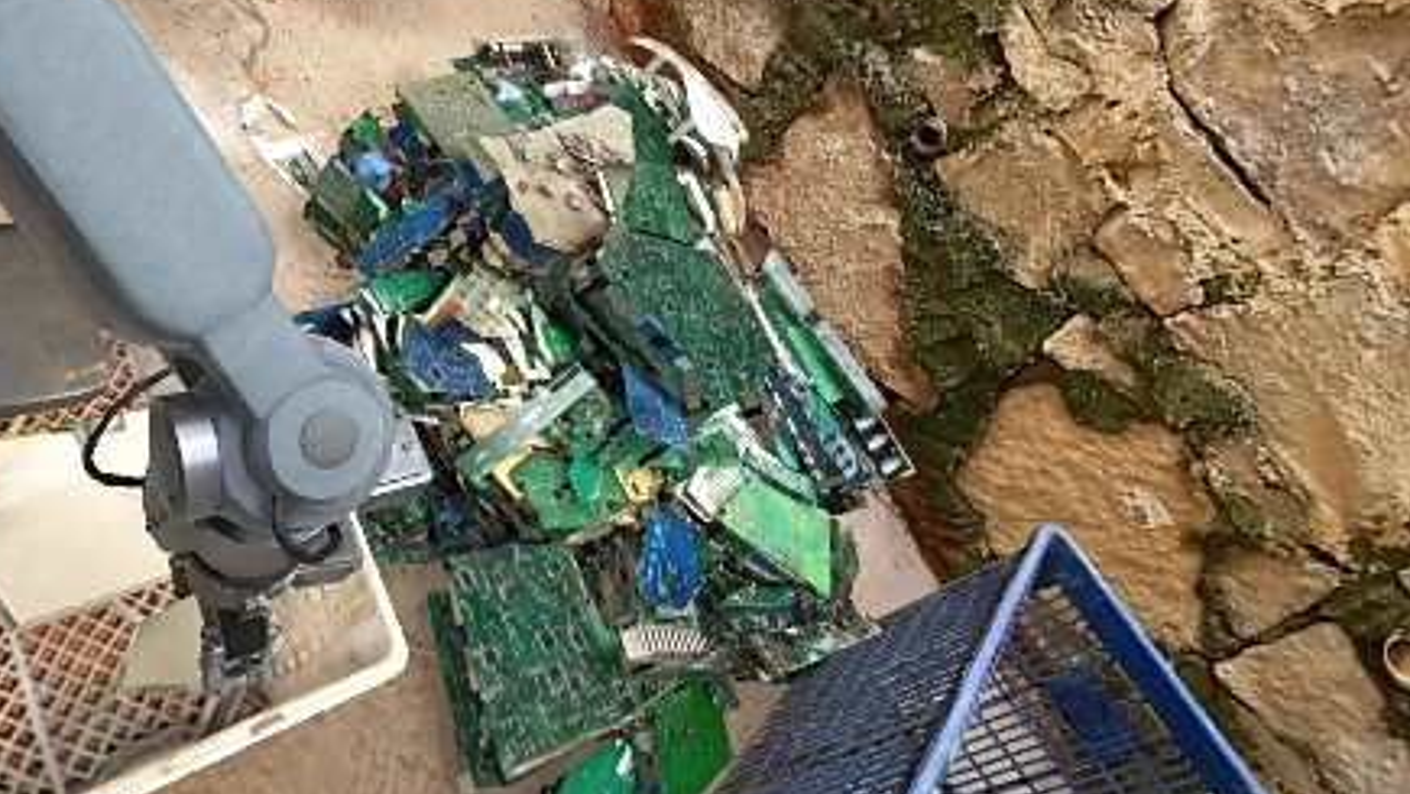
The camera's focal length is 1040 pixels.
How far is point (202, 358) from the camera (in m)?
0.444
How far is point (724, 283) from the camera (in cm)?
111.5
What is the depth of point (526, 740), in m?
0.833
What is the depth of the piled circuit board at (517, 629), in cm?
84.1
